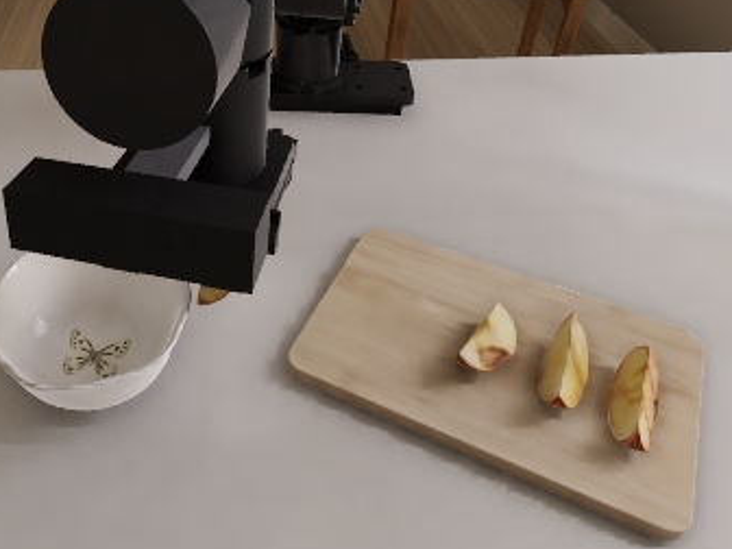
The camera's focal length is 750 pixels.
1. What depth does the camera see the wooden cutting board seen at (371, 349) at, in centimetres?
Its depth is about 48.7 cm.
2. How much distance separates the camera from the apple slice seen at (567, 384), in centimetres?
Its depth is about 46.6 cm.
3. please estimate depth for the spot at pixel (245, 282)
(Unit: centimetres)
Looks like 24.8 cm.
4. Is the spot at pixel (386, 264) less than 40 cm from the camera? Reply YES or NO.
NO.
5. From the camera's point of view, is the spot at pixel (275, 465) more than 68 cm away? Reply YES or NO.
NO.
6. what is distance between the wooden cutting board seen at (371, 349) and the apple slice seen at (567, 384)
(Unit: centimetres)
About 11.0 cm apart.
